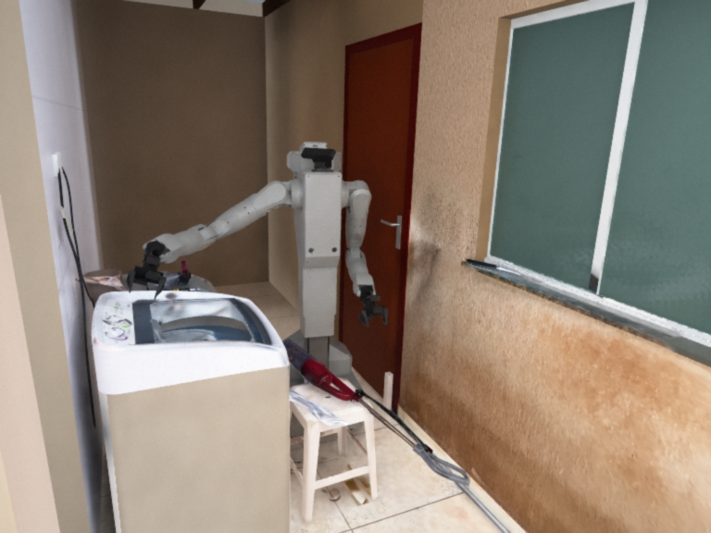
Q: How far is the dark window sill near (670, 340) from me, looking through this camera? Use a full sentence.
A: The camera sees the dark window sill near (670, 340) at a depth of 1.46 m.
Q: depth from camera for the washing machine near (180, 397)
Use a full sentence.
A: The washing machine near (180, 397) sits 1.71 m from the camera.
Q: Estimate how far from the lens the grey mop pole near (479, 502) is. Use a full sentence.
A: The distance between the lens and the grey mop pole near (479, 502) is 2.34 m.
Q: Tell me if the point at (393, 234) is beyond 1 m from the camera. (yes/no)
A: Yes.
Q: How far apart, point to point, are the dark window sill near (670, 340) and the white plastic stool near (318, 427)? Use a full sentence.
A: Taking depth into account, the dark window sill near (670, 340) and the white plastic stool near (318, 427) are 1.35 m apart.
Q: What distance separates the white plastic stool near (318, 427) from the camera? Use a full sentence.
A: The depth at the white plastic stool near (318, 427) is 2.14 m.
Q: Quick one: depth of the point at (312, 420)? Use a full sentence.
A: The camera is separated from the point at (312, 420) by 2.14 m.
